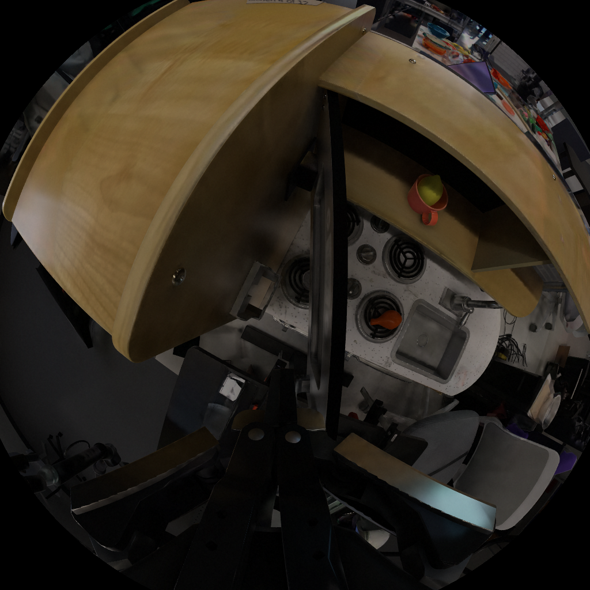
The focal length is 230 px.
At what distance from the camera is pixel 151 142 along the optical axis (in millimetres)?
96

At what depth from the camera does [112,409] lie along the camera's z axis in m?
1.083

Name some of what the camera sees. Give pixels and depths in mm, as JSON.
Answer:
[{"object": "microwave door", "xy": [323, 392], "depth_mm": 147}, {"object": "sink", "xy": [443, 345], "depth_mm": 612}, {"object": "orange squash toy", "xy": [392, 317], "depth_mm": 493}, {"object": "orange cup", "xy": [415, 200], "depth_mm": 271}]

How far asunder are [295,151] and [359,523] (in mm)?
585

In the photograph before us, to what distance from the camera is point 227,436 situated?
0.065 metres

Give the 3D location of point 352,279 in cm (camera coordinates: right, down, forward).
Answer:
(13.9, -3.7, 53.5)

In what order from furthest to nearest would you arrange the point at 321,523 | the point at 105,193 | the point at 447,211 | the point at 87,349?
the point at 87,349 → the point at 447,211 → the point at 105,193 → the point at 321,523

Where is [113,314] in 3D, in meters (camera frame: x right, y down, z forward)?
(-0.101, 0.011, 0.097)

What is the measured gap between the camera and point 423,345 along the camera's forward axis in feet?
2.016

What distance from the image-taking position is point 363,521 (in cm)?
26.6

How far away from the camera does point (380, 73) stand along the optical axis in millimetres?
118

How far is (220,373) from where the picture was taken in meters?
0.390

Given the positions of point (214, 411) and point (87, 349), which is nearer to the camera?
point (214, 411)

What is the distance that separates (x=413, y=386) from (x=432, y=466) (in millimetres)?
521

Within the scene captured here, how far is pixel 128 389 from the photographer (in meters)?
1.085

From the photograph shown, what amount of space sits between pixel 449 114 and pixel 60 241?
0.326 m

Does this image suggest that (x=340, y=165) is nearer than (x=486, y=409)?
Yes

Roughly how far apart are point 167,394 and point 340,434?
44.44 inches
